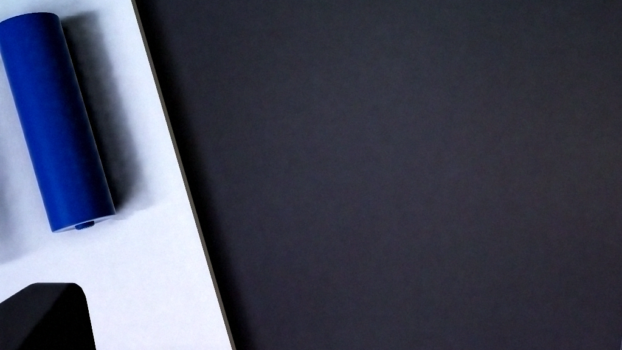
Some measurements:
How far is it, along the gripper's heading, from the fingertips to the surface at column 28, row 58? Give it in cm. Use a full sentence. The forward offset of the surface at column 28, row 58 from the gripper's fingertips along the gripper's pointing direction is 12.9 cm.
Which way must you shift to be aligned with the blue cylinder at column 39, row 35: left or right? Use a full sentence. Compared with the jaws, the blue cylinder at column 39, row 35 is off to the left.
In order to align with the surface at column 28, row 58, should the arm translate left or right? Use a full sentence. In this image, the surface at column 28, row 58 sits on the gripper's left.
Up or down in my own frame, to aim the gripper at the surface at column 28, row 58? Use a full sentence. For pointing at the surface at column 28, row 58, the required vertical shift in gripper coordinates is down.
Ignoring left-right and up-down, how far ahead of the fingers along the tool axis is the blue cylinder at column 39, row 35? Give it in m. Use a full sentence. To be level with the blue cylinder at column 39, row 35, the gripper must still advance 0.133 m.
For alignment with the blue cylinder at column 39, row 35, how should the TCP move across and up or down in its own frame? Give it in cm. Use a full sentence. To center the blue cylinder at column 39, row 35 on the tool axis, the gripper moves 7.7 cm to the left and 1.9 cm down.
